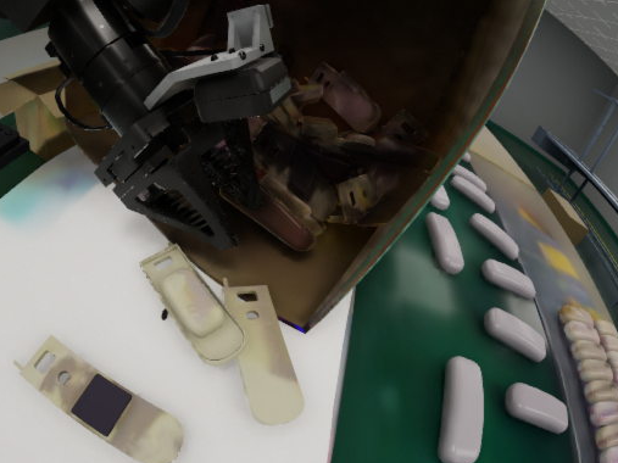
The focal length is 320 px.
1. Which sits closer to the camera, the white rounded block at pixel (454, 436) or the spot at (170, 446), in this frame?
Should be the spot at (170, 446).
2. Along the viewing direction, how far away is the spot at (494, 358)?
About 28.4 cm from the camera.
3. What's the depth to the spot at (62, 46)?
The spot at (62, 46) sits about 14.1 cm away.
